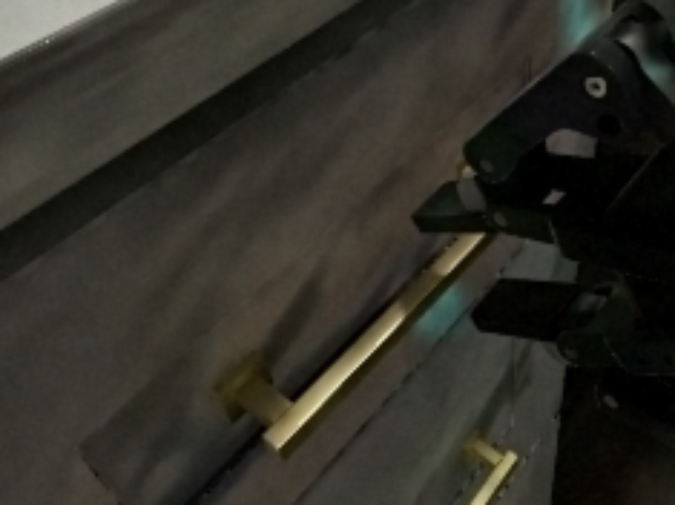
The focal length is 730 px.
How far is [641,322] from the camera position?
19.1cm

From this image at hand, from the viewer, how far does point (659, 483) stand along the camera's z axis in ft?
3.175

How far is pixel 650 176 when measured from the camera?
0.513ft

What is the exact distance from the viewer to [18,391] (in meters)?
0.184

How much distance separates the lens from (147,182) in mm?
183

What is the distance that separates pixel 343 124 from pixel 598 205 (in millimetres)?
82

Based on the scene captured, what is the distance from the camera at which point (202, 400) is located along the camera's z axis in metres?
0.245

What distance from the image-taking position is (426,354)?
1.181 feet

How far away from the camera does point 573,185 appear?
0.205 m

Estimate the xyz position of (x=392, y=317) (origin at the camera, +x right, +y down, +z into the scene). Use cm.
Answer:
(2.0, 2.1, 25.7)

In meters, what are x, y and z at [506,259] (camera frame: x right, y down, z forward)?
(0.091, 0.002, 0.378)

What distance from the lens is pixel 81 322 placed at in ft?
0.617

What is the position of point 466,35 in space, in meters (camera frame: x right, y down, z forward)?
(0.048, -0.079, 0.253)
